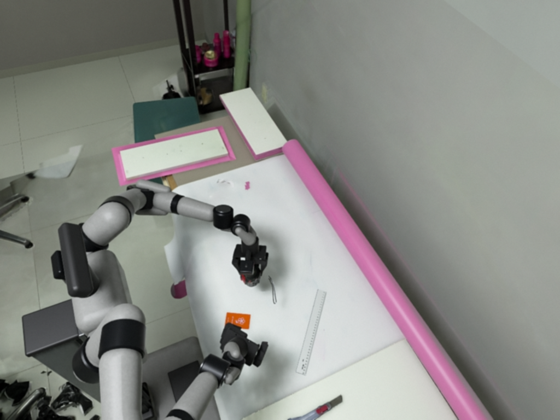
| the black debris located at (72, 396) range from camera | 197 cm. |
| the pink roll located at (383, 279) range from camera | 145 cm. |
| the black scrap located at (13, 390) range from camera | 201 cm. |
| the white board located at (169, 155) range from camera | 185 cm. |
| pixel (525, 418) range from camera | 146 cm. |
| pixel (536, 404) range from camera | 139 cm. |
